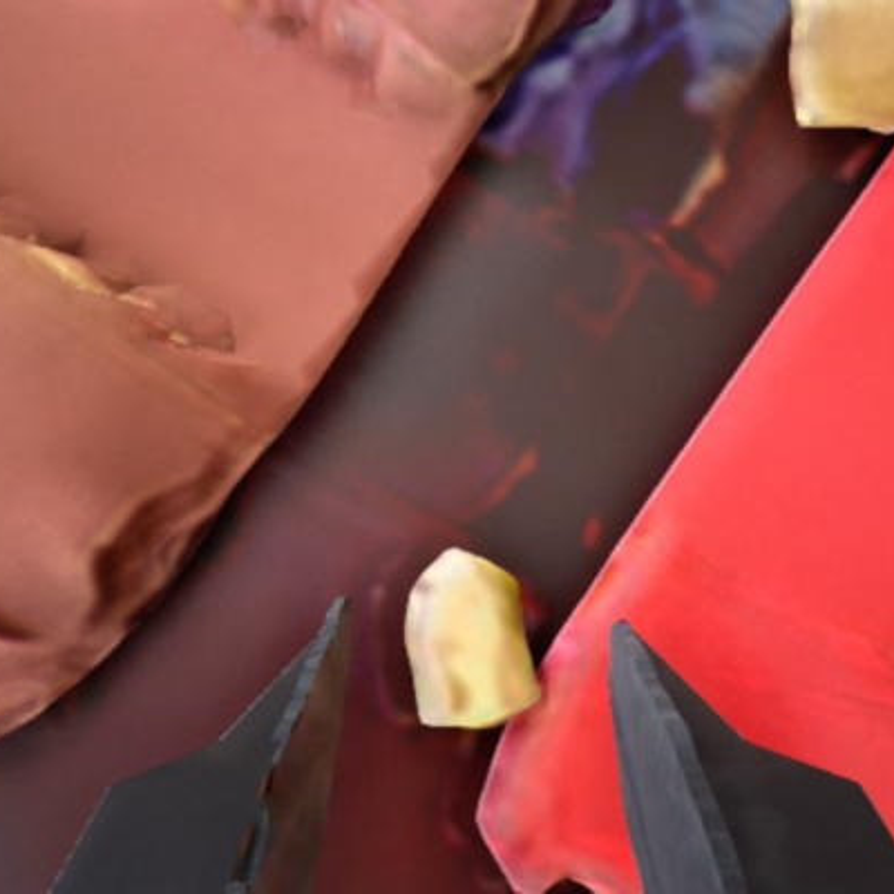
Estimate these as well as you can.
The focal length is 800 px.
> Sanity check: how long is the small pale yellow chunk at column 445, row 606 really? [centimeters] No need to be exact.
2
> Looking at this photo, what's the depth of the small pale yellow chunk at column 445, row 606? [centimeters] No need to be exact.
10
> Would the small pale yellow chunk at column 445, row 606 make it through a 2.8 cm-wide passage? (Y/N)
Y
